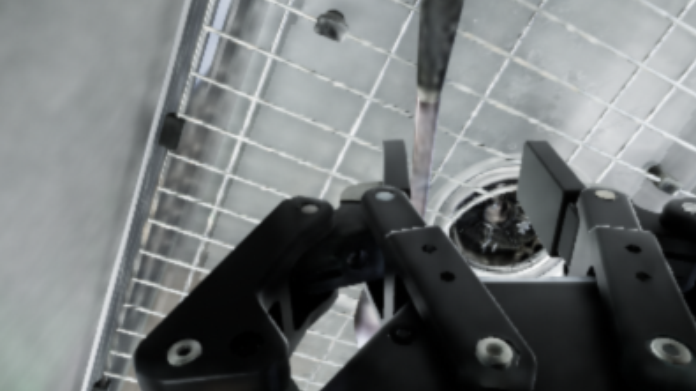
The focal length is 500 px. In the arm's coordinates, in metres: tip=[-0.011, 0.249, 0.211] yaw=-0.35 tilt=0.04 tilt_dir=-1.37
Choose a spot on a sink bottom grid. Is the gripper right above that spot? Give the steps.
Sink bottom grid: at (575, 39)
Going straight down, the gripper lands at: (422, 68)
Offset right in the picture ≈ 0.093 m
Offset up in the picture ≈ 0.006 m
Picture right, in the arm's axes = (cos(yaw), sin(yaw)) = (cos(-0.35), sin(-0.35)) = (0.939, -0.343)
Picture up, in the arm's axes = (-sin(yaw), cos(yaw)) = (0.343, 0.939)
Move = offset right × picture right + offset up × picture up = 0.093 × (0.939, -0.343) + 0.006 × (0.343, 0.939) = (0.089, -0.026) m
Target = tip + move = (-0.011, 0.249) + (0.089, -0.026) = (0.078, 0.223) m
Length of the move = √(0.089² + (-0.026)²) = 0.093 m
Lined up (within 0.02 m)? 0.093 ≥ 0.02, so no
